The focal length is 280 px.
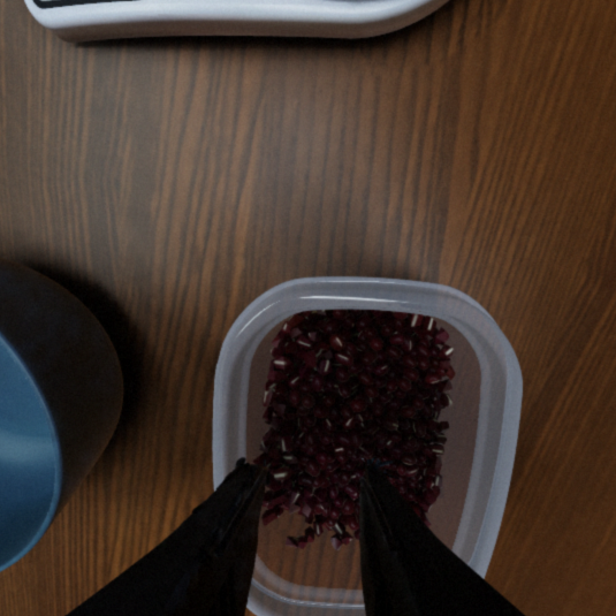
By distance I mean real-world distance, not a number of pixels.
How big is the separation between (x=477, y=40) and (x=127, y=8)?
6.39 inches

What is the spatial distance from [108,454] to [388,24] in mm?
299

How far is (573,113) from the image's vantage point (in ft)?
0.436

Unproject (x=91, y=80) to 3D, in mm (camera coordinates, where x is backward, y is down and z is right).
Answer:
(-161, -118, -108)

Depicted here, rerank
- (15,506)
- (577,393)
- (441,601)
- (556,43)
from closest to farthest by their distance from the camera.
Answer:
1. (441,601)
2. (556,43)
3. (577,393)
4. (15,506)

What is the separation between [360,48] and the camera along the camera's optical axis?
0.462 feet

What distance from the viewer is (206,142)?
160 millimetres

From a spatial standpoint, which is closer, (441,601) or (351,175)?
(441,601)

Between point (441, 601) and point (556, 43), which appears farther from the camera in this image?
point (556, 43)

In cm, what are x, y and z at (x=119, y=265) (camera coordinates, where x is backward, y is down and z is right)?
(-18.2, -2.5, -10.7)

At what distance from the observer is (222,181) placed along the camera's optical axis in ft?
0.537

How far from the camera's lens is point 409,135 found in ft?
0.479

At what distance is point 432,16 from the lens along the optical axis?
0.438 ft

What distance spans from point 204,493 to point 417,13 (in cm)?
30.4

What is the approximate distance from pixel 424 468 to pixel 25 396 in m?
0.249

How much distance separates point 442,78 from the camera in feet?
0.454

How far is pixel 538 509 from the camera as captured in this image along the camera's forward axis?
185mm
